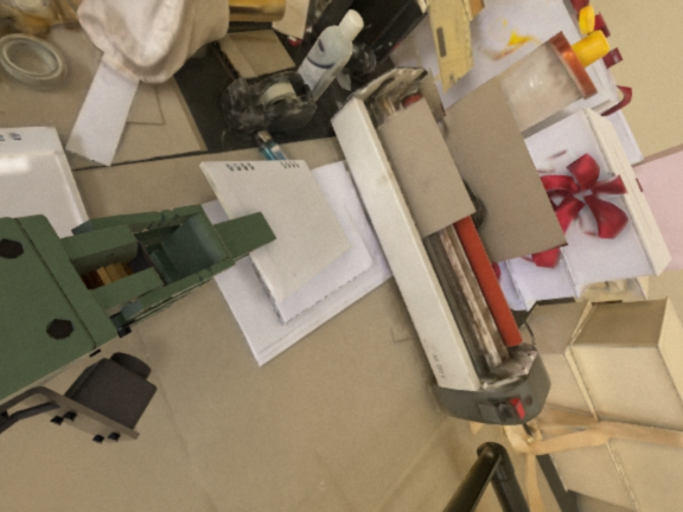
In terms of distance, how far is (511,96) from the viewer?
36.7 cm

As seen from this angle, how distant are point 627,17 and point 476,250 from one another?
1742 millimetres

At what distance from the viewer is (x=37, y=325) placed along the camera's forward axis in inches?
2.30

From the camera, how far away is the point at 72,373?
0.550ft

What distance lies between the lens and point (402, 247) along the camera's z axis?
34.1cm

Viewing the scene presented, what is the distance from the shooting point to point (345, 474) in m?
0.279

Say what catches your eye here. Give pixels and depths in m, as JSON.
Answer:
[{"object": "small white capped bottle", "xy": [331, 56], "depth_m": 0.322}, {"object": "white booklet", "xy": [282, 185], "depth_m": 0.258}, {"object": "small round grey lid", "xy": [21, 56], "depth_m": 0.186}]

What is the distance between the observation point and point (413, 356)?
38.1cm

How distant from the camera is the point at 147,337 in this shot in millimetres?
200

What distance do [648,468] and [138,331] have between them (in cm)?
65.4

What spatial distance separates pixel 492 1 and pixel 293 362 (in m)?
0.559

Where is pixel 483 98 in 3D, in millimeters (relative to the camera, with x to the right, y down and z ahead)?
(165, -190, 375)

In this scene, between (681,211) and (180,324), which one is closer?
(180,324)

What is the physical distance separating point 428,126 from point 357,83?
0.634 feet

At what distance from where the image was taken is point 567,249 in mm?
416

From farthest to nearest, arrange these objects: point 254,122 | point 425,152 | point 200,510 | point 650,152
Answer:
point 650,152 → point 425,152 → point 254,122 → point 200,510

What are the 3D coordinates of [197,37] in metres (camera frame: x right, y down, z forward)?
(-0.136, -0.204, 0.250)

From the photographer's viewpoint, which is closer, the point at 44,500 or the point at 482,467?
the point at 44,500
